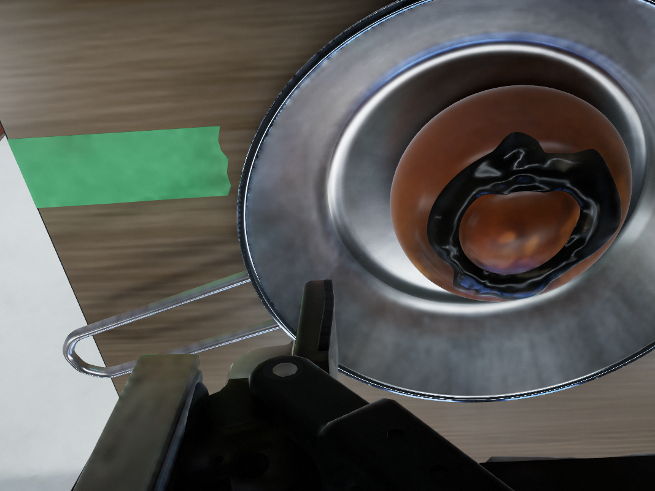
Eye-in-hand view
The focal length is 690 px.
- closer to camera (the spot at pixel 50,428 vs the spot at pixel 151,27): the spot at pixel 151,27
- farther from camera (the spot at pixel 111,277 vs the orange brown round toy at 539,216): the spot at pixel 111,277
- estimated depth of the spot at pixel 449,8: 15 cm
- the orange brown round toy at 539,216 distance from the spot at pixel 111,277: 14 cm
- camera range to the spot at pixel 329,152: 19 cm
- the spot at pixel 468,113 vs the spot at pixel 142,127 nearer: the spot at pixel 468,113
